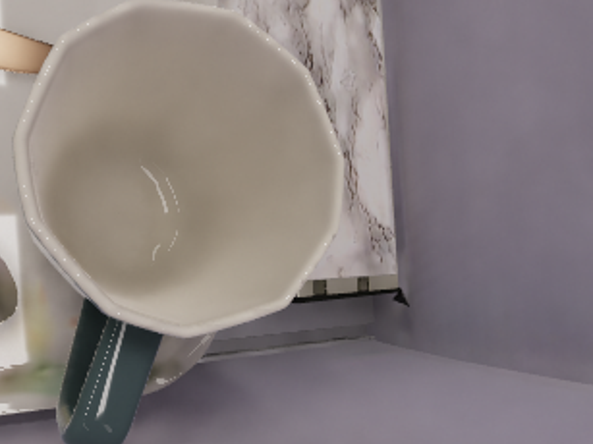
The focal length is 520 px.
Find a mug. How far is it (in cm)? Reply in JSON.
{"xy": [178, 232], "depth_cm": 23.4}
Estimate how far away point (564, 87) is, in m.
0.220
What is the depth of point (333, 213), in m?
0.149
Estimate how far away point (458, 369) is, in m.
0.262
